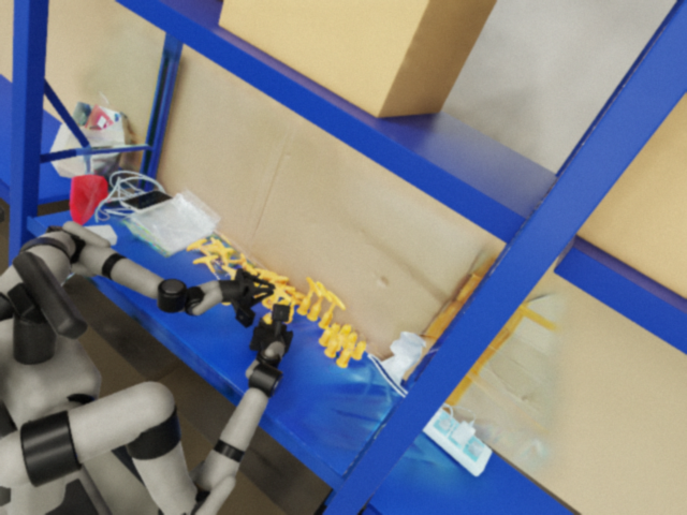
the clear plastic bag at pixel column 191, row 226 distance from lens	1.5 meters
the white plastic bag at pixel column 403, row 361 / the clear plastic bag at pixel column 191, row 226 distance	0.8 meters
the phone at pixel column 152, row 201 vs the surface at column 511, row 214 farther	the phone at pixel column 152, row 201
the white plastic bag at pixel column 403, row 361/the surface at column 652, row 97 closer to camera	the surface at column 652, row 97
the surface at column 553, row 19 compared to the surface at column 637, row 278, nearer	the surface at column 637, row 278
